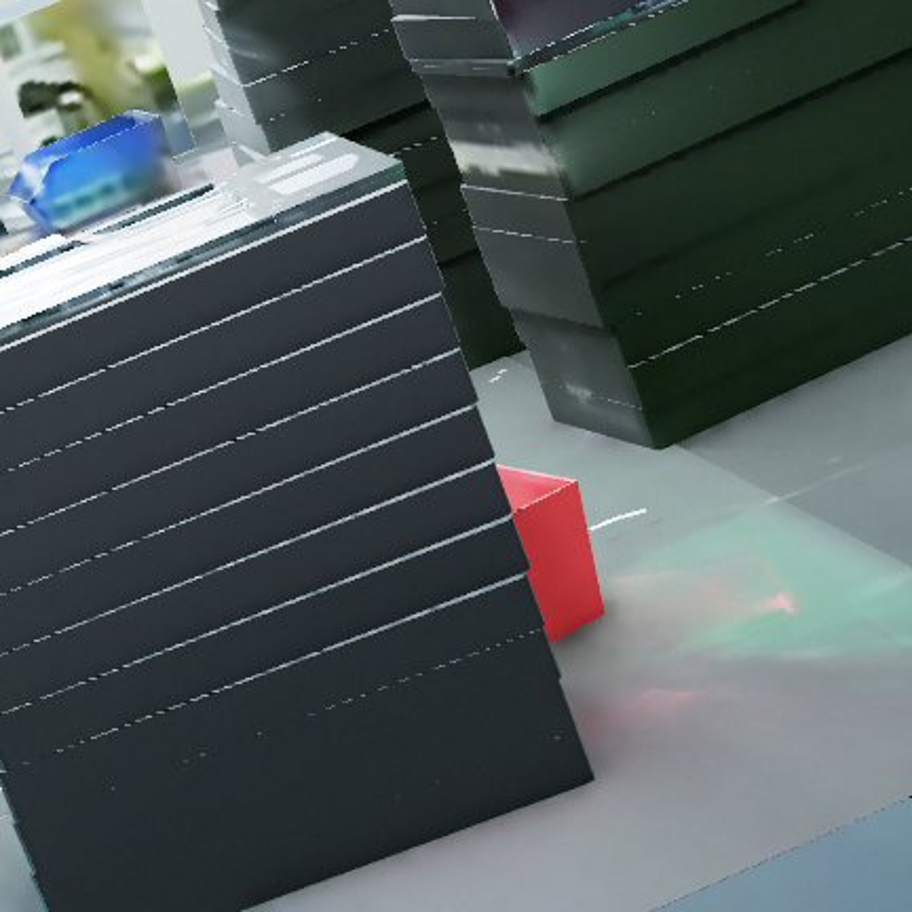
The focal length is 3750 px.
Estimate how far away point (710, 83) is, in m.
2.062
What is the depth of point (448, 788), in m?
1.642
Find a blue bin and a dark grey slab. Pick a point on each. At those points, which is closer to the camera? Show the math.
Blue bin: at (77, 167), depth ≈ 333.6 cm
Dark grey slab: at (79, 541), depth ≈ 162.3 cm
Comparison: 162.3 < 333.6
Closer to the camera: dark grey slab
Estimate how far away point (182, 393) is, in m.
1.622
